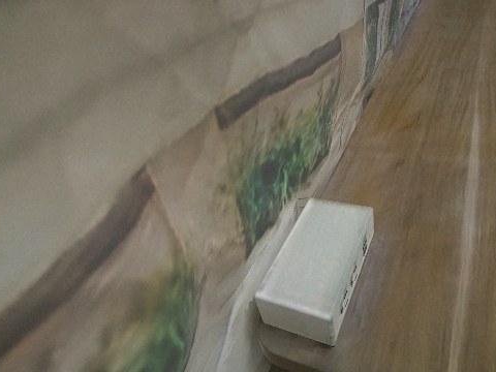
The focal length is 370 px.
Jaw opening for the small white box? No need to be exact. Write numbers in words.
Eight centimetres
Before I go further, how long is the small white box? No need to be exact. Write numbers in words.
Fourteen centimetres
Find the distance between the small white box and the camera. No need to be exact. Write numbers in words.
Thirty-seven centimetres
